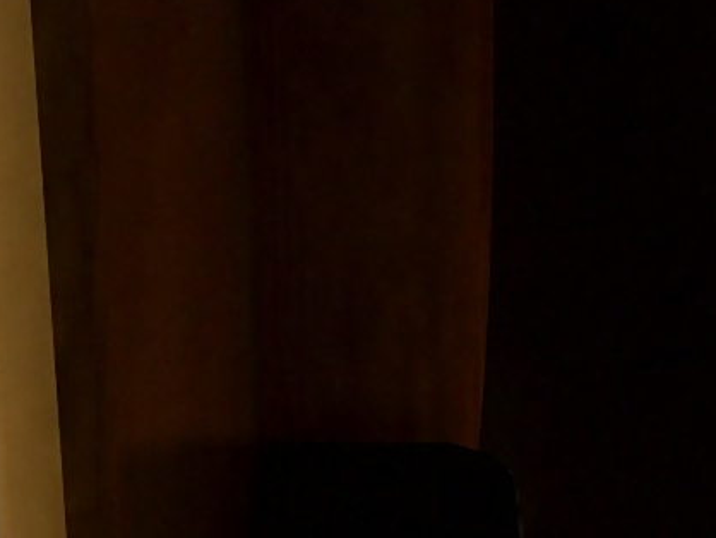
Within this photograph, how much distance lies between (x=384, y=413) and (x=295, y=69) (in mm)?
15

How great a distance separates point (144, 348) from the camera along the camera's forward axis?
0.044 m

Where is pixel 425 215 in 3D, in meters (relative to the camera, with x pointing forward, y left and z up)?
(0.077, -0.003, 0.002)

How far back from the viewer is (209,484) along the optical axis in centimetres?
5.5

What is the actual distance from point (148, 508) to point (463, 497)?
0.026 meters

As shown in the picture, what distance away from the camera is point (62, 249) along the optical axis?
0.127 ft

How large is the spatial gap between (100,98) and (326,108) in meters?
0.032

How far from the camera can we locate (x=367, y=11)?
2.82 inches

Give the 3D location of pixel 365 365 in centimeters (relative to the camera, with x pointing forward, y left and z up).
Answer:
(7.5, 0.0, -0.4)

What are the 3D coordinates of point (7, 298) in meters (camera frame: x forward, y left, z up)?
(0.039, 0.007, -0.001)

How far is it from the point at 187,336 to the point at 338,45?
0.072 feet

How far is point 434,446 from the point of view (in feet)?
0.233

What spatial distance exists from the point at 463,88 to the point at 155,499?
0.130 feet

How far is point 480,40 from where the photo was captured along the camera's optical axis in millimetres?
91

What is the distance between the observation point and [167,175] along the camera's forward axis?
4.8 centimetres

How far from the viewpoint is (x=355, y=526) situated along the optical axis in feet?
0.218

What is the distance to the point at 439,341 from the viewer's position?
0.267 ft
